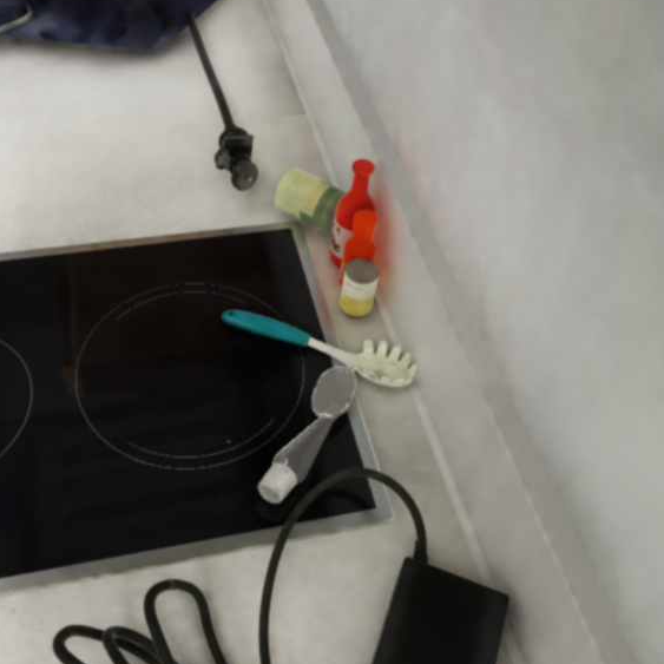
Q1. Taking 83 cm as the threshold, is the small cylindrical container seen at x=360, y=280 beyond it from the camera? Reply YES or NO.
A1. NO

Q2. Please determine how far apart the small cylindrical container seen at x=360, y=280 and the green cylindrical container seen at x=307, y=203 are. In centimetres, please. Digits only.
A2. 11.2

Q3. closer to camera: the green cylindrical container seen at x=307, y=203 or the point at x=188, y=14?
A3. green cylindrical container seen at x=307, y=203

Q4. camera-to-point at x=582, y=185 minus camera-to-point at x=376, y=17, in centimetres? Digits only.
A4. -25.2

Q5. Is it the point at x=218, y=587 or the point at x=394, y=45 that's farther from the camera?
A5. point at x=394, y=45

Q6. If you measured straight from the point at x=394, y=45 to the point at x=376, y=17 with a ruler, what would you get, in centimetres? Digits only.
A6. 4.8

